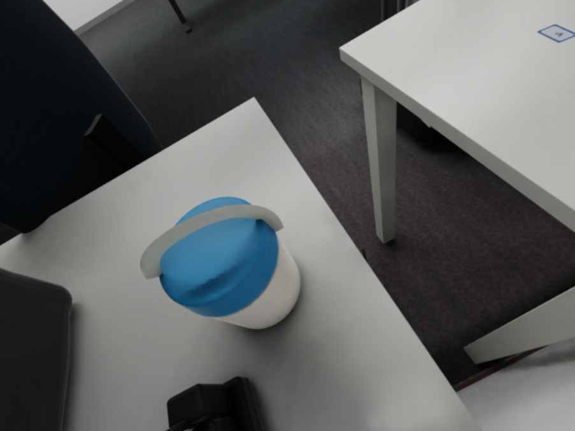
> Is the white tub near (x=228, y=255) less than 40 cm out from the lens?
Yes.
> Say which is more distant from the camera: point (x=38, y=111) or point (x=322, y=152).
point (x=322, y=152)
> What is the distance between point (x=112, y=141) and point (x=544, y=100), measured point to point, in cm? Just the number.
78.2
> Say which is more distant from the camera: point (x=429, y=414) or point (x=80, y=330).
point (x=80, y=330)
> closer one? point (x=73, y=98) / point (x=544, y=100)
point (x=544, y=100)
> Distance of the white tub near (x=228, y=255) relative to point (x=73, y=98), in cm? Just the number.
60.7
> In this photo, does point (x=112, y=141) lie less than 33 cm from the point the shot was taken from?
No.
